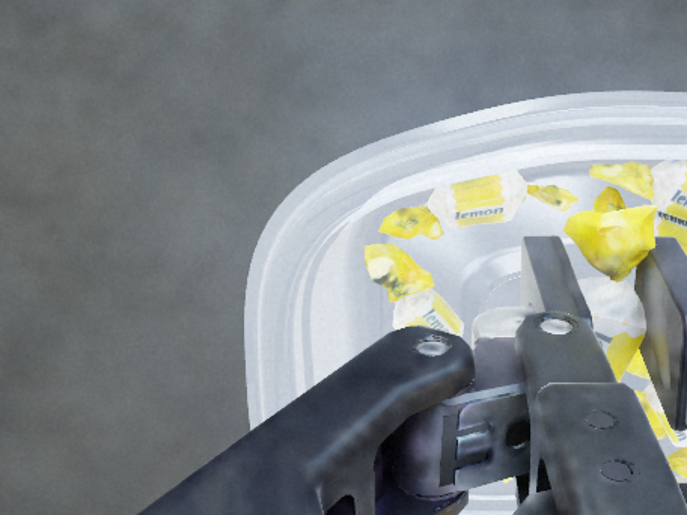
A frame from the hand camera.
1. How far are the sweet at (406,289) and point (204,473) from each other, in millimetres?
~159 mm
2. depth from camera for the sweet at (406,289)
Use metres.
~0.249 m
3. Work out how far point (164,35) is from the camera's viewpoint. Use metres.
~0.238 m
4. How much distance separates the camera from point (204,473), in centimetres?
~9.5 cm
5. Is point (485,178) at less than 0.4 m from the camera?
yep
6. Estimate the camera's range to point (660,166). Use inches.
~9.0 in
